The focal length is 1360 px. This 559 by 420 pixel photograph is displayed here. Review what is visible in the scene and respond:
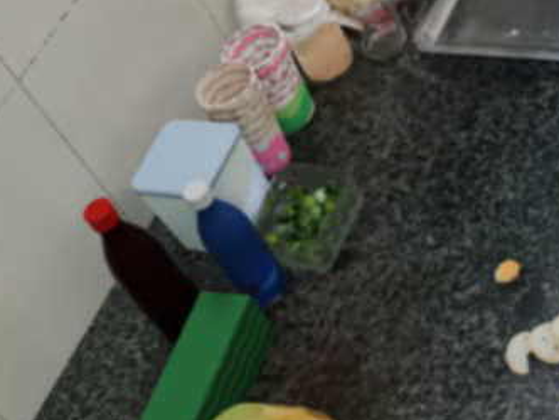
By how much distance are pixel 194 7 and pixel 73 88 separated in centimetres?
24.7

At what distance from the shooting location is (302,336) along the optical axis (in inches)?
62.57

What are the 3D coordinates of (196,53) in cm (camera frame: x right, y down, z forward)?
(-11.1, -21.1, 185.6)

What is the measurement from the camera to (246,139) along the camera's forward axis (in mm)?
1718

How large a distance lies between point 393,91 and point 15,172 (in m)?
0.49

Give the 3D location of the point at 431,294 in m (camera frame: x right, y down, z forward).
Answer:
(0.173, 0.096, 1.547)

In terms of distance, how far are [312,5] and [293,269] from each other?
0.36m

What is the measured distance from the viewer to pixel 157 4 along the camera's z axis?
1.78 m

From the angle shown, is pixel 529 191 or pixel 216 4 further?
pixel 216 4

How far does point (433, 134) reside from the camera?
1.71 m

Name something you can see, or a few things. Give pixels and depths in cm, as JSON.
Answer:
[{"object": "container", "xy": [191, 156], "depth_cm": 165.8}, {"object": "dark bottle", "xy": [155, 269], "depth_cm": 155.2}, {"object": "blue bottle", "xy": [228, 235], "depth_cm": 155.0}]

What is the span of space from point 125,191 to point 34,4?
0.923 ft

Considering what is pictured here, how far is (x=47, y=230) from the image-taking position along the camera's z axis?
1.67 metres

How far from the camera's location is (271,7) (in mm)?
1866

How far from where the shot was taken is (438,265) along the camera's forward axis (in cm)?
156.9

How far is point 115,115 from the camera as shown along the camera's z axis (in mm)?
1741

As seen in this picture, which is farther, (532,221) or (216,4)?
(216,4)
